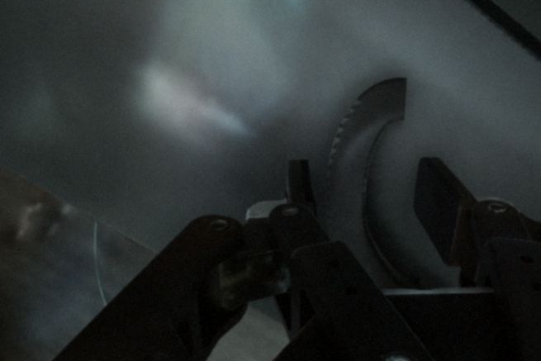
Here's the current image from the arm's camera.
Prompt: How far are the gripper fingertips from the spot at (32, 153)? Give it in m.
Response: Around 0.123m to the spot at (32, 153).

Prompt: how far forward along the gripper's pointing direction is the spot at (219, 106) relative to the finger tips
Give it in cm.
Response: 1.9cm or so.

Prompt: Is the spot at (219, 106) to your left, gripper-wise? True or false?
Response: true

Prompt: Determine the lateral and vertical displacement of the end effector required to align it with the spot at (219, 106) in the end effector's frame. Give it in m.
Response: The gripper should go 0.052m left and 0.022m up.

